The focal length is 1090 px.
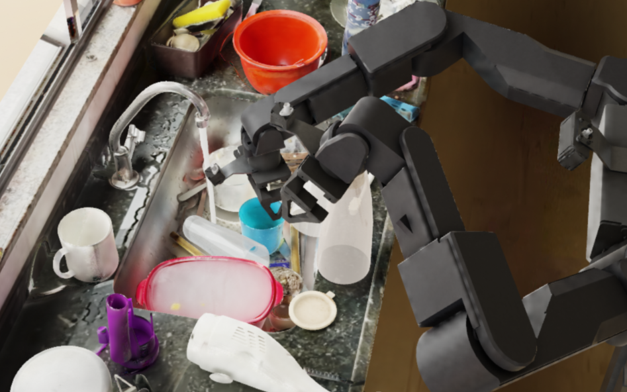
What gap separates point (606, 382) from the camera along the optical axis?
2.04 m

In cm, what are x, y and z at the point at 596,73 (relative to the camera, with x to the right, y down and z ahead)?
(45.4, -19.7, 174.7)

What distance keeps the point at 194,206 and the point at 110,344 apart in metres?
0.52

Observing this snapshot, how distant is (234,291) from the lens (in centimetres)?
185.7

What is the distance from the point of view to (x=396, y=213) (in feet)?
4.31

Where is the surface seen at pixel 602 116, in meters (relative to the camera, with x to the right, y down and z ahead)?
(0.454, -0.126, 1.711)

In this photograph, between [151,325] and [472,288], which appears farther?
[151,325]

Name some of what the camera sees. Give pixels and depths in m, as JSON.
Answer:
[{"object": "white cup", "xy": [79, 249], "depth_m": 1.745}, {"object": "round beige disc", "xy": [309, 314], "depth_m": 1.772}, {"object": "chrome tap", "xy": [127, 179], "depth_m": 1.966}]

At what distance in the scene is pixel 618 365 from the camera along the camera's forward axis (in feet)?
6.47

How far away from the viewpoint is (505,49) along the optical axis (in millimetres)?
1795

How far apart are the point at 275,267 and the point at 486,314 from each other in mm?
805

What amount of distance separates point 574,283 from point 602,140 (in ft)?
1.01

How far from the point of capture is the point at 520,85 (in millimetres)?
1783

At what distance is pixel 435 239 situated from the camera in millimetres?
1241

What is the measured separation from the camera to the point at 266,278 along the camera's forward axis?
1.87m

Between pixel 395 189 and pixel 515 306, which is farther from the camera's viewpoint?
pixel 395 189

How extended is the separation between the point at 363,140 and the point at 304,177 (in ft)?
0.36

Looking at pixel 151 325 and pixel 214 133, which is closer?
pixel 151 325
